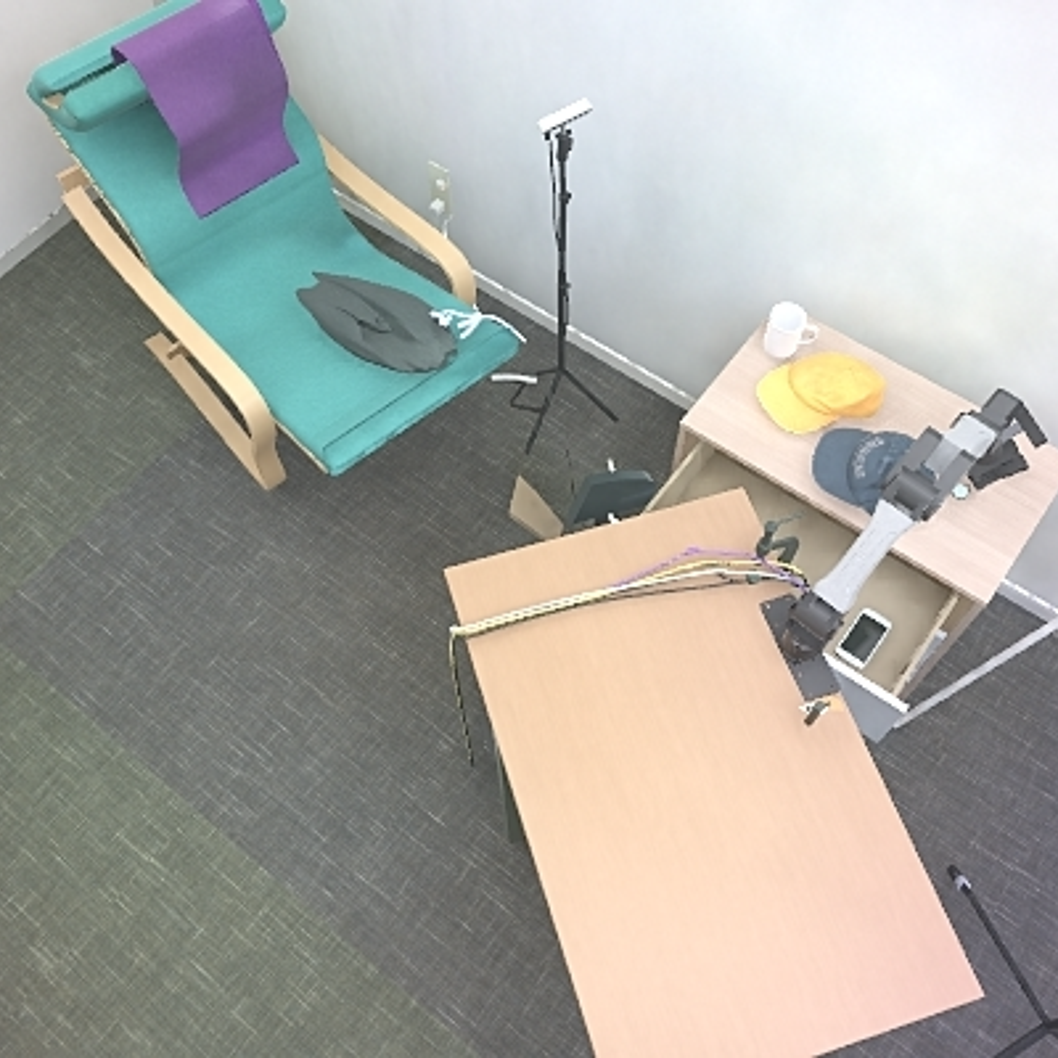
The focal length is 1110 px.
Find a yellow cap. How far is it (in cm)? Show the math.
Location: (794, 400)
Edge pixels: (764, 404), (880, 377)
Span in the image = sqrt((880 - 764)^2 + (404 - 377)^2) = 119 px
Physical span ≈ 23.8 cm
Depth = focal length * physical span / span in the image = 1110 * 23.8 / 119 = 222.0 cm
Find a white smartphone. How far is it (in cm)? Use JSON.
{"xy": [868, 630], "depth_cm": 227.0}
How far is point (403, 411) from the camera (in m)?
2.527
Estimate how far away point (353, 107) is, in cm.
311.3
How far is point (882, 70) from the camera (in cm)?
196.5
